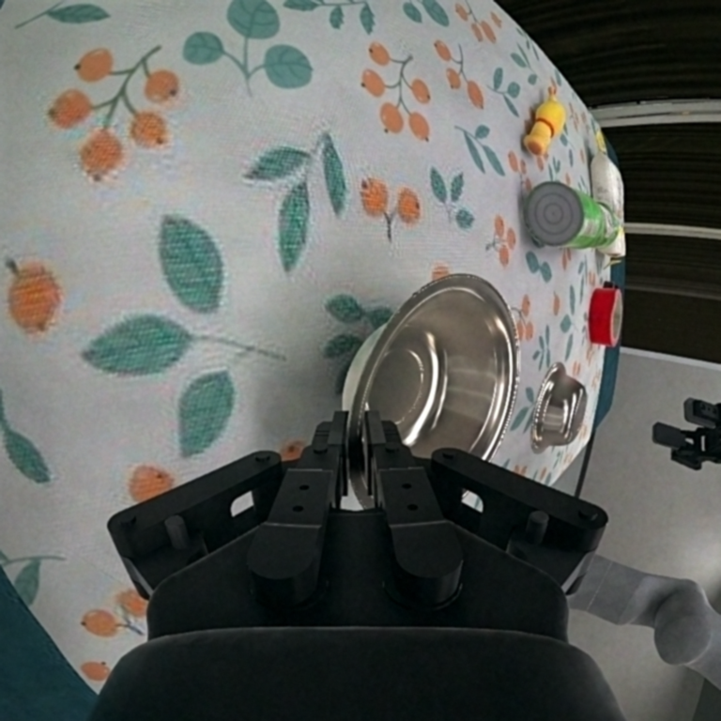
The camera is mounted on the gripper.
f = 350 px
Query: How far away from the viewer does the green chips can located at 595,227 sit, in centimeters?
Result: Along the camera's viewing axis, the green chips can located at 595,227 is 29.5 centimeters out.
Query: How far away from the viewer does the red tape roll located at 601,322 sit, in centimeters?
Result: Along the camera's viewing axis, the red tape roll located at 601,322 is 48.5 centimeters out.
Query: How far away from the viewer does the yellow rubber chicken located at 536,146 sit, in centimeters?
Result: Along the camera's viewing axis, the yellow rubber chicken located at 536,146 is 28.6 centimeters out.
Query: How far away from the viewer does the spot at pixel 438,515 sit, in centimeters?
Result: Along the camera's viewing axis, the spot at pixel 438,515 is 6.9 centimeters out.
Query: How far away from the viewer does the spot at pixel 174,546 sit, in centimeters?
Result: Along the camera's viewing axis, the spot at pixel 174,546 is 7.1 centimeters out.
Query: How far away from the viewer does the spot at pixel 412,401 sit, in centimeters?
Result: Along the camera's viewing axis, the spot at pixel 412,401 is 21.2 centimeters out.
